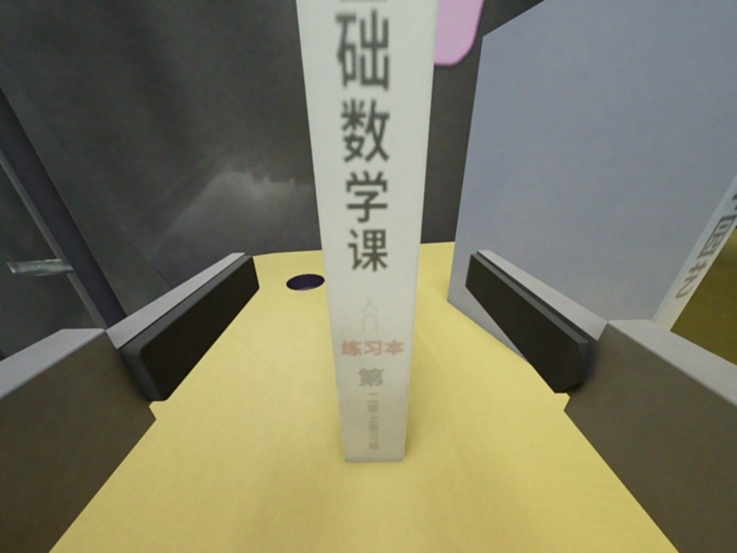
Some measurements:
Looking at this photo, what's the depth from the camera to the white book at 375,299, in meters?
0.093 m.

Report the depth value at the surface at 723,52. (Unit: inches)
That's 3.8 in.

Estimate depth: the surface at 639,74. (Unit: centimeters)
Depth: 11.9 cm.

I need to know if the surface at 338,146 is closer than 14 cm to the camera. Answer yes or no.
Yes

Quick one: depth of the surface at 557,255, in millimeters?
I'd say 169 mm.

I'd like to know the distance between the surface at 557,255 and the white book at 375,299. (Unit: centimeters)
About 15.3 cm apart.

